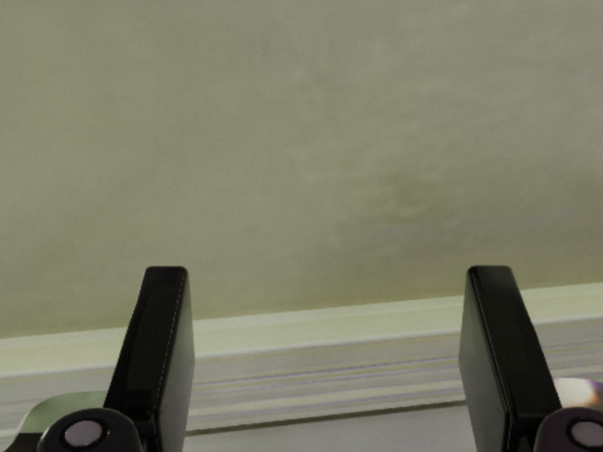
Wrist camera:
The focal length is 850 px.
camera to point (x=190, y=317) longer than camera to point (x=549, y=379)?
yes
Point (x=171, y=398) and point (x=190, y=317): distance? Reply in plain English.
Looks like 0.025 m.
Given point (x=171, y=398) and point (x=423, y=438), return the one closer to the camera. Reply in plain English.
That would be point (x=171, y=398).
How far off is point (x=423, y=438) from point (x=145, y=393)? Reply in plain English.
About 0.288 m.
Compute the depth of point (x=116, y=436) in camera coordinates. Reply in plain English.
It's roughly 0.103 m from the lens.
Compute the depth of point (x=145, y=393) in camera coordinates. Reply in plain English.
0.114 m, roughly.
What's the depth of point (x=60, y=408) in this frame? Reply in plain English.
Maybe 0.117 m.
